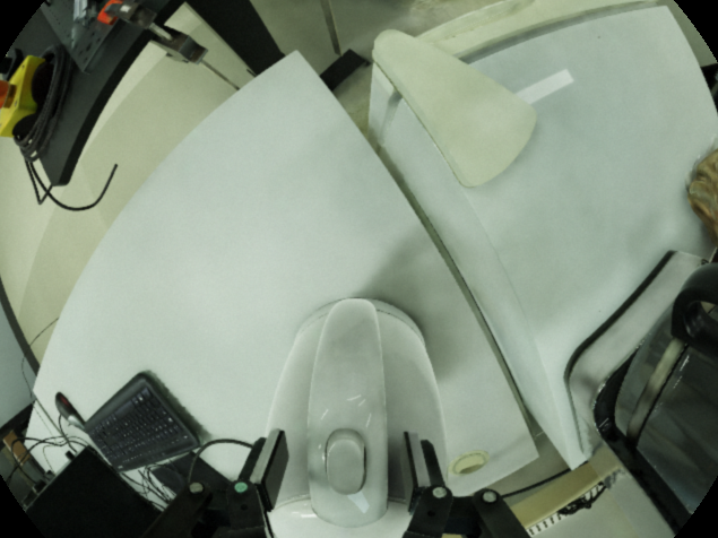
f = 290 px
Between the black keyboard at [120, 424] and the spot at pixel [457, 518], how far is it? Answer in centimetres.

64.1 centimetres

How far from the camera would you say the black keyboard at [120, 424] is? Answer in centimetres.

37.2 centimetres

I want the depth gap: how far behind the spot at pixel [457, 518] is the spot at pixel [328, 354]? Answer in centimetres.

5.1 centimetres

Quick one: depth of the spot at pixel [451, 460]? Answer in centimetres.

38.4 centimetres

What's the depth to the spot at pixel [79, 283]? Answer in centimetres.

32.7 centimetres

